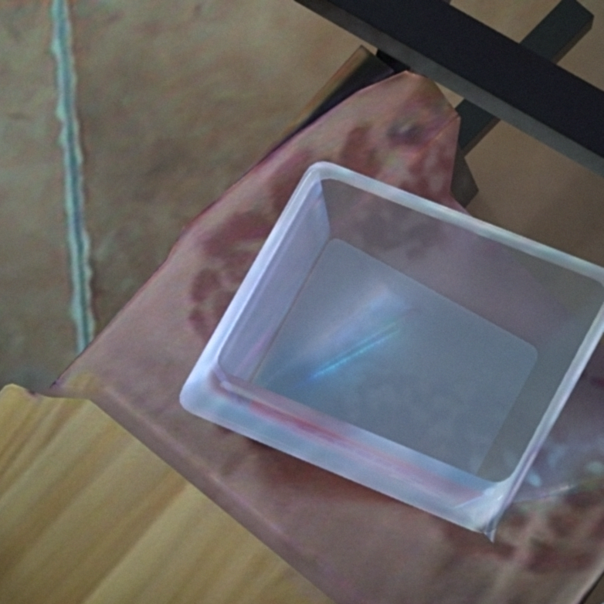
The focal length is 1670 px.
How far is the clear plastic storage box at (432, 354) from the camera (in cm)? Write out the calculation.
Actual size ≈ 19.7 cm
Endpoints: (246, 275), (561, 410)
Size in the image = √((561 - 246)² + (410 - 275)²) = 343 px
Distance from the camera = focal length · actual size / size in the image = 1670 · 19.7 / 343 = 95.9 cm
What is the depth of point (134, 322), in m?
1.098
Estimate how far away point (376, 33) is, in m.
0.819
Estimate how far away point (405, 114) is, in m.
1.099
